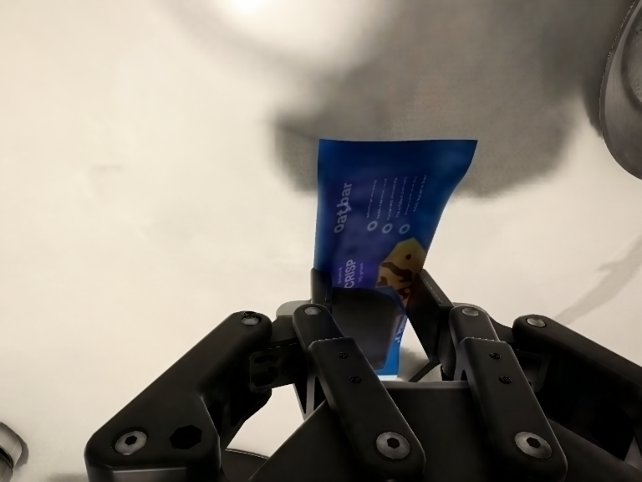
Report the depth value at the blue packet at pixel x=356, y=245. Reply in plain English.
The camera is 14.8 centimeters from the blue packet at pixel x=356, y=245.

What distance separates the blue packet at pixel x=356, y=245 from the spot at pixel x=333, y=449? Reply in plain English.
Best guess: 8.2 centimeters.

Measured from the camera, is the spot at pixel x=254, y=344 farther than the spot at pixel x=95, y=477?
yes

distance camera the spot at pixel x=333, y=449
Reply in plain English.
I'd say 7.6 centimeters.

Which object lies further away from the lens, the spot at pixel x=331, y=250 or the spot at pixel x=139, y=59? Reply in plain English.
The spot at pixel x=139, y=59 is the more distant one.

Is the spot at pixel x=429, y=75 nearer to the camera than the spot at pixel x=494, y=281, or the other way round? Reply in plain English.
The nearer one is the spot at pixel x=429, y=75.

